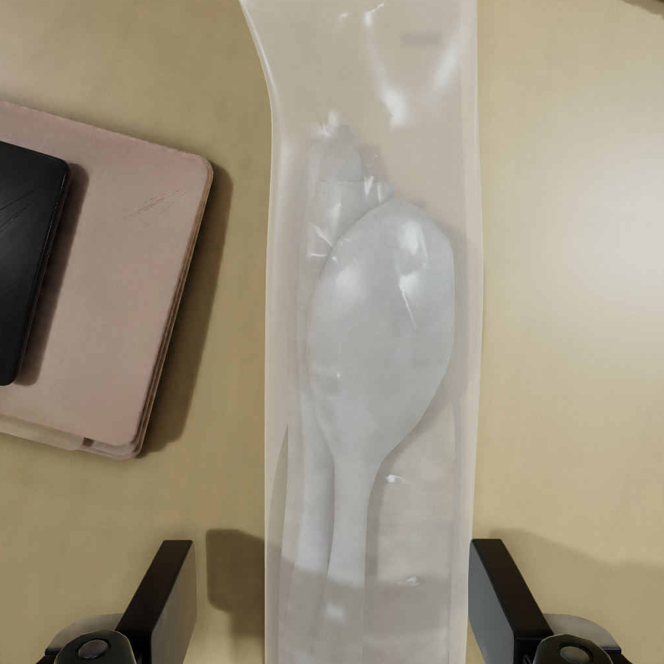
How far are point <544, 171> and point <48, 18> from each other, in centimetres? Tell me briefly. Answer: 11.8 centimeters
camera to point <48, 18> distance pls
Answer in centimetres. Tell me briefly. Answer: 13.8 centimeters.
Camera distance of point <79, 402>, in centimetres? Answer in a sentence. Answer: The depth is 13.9 centimeters.
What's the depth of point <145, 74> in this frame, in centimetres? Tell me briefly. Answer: 14.0 centimeters.
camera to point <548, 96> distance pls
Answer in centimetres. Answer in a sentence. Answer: It's roughly 14.0 centimeters from the lens.
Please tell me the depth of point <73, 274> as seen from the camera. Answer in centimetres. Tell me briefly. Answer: Approximately 13.6 centimeters.
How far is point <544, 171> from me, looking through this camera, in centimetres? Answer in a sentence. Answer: Point <544, 171> sits about 14.3 centimeters away.
